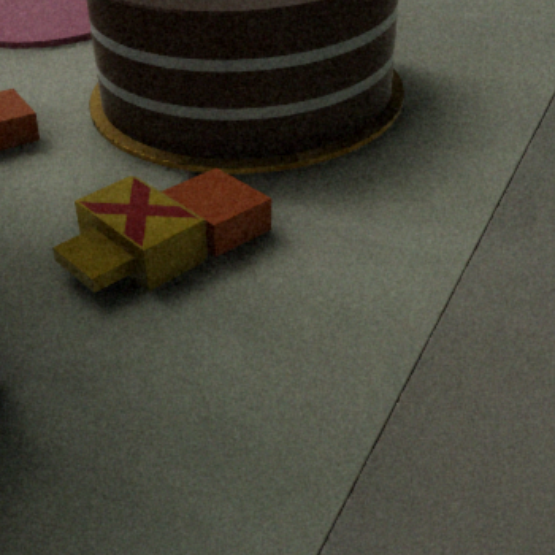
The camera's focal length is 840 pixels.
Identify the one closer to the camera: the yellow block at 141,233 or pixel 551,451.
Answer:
Pixel 551,451.
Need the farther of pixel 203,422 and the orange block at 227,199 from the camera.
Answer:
The orange block at 227,199.
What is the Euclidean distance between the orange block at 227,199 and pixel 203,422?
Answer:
About 97 mm.
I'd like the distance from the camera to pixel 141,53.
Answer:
About 338 mm.
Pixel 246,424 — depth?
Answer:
About 245 mm.
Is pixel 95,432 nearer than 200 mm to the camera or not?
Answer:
No.
